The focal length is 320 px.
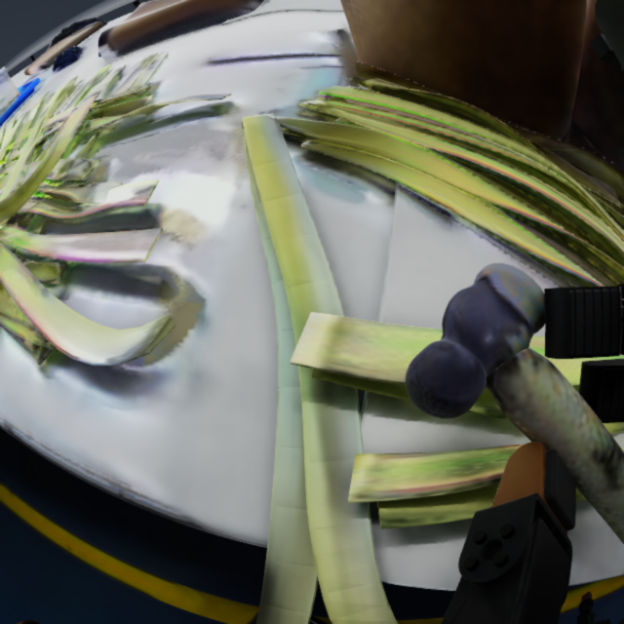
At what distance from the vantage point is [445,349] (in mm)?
87

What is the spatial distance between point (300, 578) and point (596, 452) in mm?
161

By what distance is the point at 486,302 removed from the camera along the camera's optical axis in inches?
3.59

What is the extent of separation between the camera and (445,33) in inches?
7.49

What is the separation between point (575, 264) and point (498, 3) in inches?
8.78

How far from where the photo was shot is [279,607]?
0.424ft

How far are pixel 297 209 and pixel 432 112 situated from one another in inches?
6.00

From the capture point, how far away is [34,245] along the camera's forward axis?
225 mm

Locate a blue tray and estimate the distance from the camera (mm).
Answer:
(18, 100), 486 mm

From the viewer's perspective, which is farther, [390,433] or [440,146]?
[440,146]

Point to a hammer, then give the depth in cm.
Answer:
(472, 338), 8.8 cm

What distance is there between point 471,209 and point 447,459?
162mm

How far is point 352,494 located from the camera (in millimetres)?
127

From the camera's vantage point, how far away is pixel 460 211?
0.194 meters

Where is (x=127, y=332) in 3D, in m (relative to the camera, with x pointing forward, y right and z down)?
(0.176, -0.115, 0.013)

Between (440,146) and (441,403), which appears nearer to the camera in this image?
(441,403)

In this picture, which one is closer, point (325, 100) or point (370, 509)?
point (370, 509)

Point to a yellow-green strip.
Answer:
(431, 123)

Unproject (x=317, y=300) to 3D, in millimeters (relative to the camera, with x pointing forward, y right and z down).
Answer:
(192, 3, -7)

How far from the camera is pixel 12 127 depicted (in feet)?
1.312
